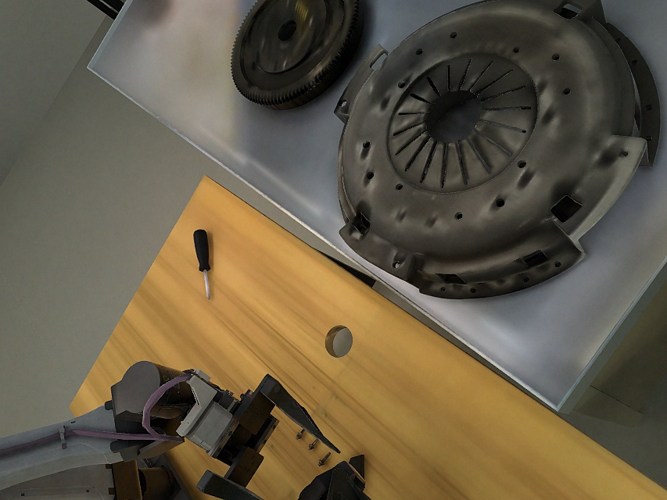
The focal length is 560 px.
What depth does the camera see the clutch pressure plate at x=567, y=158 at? The clutch pressure plate at x=567, y=158 has a depth from the camera of 63.4 cm.
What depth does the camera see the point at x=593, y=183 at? The point at x=593, y=183 has a depth from the camera of 62.1 cm.
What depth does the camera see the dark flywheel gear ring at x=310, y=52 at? The dark flywheel gear ring at x=310, y=52 has a depth from the camera of 96.3 cm.
